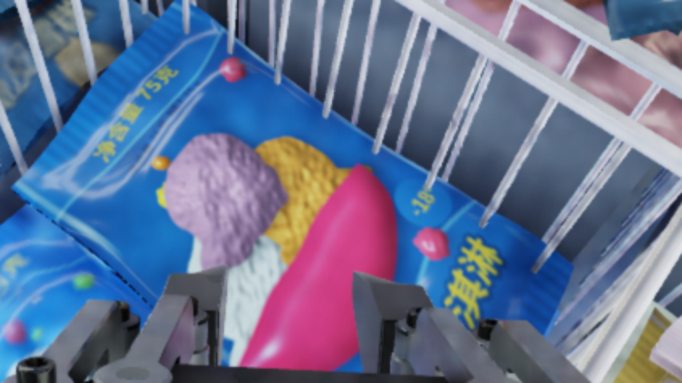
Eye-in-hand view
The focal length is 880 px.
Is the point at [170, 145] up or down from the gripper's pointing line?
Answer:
up
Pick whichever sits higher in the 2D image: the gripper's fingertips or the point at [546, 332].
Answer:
the gripper's fingertips
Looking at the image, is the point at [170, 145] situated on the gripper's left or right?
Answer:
left
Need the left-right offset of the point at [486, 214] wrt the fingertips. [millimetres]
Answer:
66 mm right
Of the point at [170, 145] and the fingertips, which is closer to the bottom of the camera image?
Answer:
the fingertips
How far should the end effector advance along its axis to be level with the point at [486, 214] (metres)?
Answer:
0.056 m
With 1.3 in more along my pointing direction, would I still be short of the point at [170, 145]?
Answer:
yes
